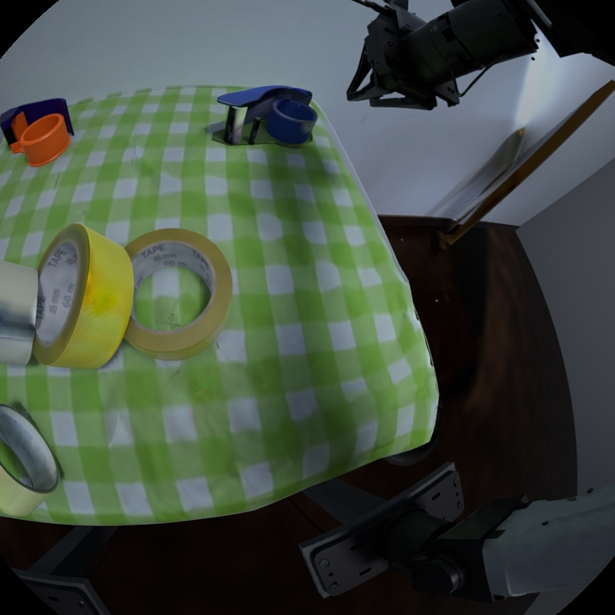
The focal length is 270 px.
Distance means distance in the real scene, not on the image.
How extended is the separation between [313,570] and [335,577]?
0.02 metres

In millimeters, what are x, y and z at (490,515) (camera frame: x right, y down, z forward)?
(136, 155, 128)

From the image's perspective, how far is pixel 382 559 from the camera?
0.19 meters

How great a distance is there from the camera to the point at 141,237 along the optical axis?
0.20m

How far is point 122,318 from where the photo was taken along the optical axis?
158 millimetres

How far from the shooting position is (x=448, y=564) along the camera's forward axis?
109 mm

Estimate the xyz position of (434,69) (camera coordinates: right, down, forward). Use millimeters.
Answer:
(104, -194, 145)

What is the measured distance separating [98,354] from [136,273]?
0.08 m

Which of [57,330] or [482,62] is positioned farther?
[57,330]

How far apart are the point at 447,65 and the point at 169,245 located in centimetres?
27.8

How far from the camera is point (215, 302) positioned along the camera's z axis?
0.20 meters

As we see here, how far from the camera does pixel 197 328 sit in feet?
0.63

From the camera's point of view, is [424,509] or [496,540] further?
[424,509]

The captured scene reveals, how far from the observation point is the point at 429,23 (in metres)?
0.11

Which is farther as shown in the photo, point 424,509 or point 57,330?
point 424,509

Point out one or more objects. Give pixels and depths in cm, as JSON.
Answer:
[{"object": "blue tape dispenser", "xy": [289, 113], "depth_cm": 36.3}, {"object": "yellow tape roll", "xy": [215, 276], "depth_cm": 21.0}, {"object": "pale tape roll", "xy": [36, 452], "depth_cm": 13.0}]

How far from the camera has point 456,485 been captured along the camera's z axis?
9.82 inches

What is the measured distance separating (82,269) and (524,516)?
0.33 meters
